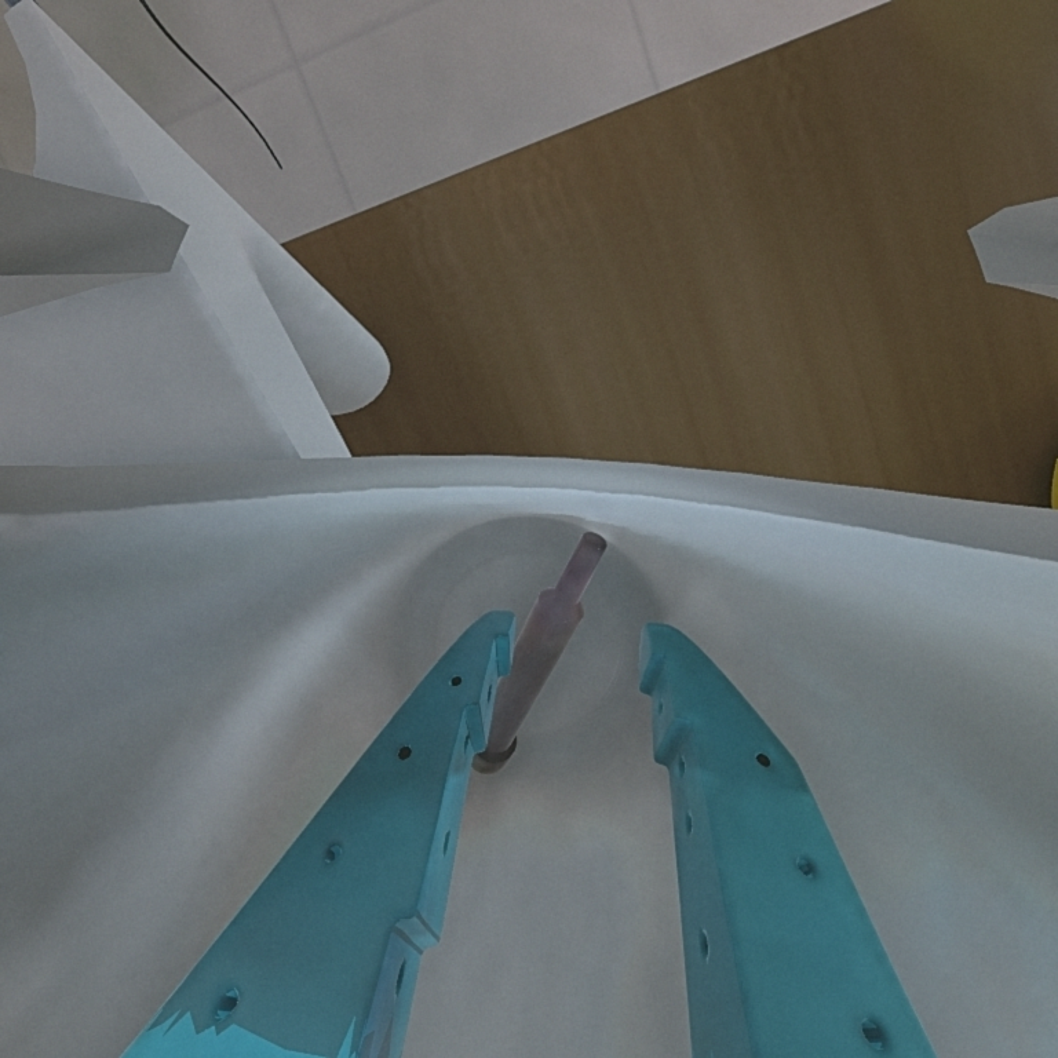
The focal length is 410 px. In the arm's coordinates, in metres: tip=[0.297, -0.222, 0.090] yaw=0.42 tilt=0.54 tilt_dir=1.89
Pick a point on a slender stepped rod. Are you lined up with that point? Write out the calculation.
Slender stepped rod: at (528, 682)
Where the gripper would land: (575, 554)
Gap right in the picture ≈ -0.013 m
Gap up in the picture ≈ -0.028 m
Picture right, in the arm's axes = (cos(yaw), sin(yaw)) = (cos(0.42), sin(0.42)) = (0.913, 0.408)
Picture up, in the arm's axes = (-sin(yaw), cos(yaw)) = (-0.408, 0.913)
Move = gap right × picture right + gap up × picture up = -0.013 × (0.913, 0.408) + (-0.028) × (-0.408, 0.913) = (0.000, -0.031) m
Target = tip + move = (0.297, -0.222) + (0.000, -0.031) = (0.297, -0.253) m
Distance to move = √(0.000² + (-0.031)²) = 0.031 m
Lined up (within 0.02 m)? 0.031 ≥ 0.02, so no
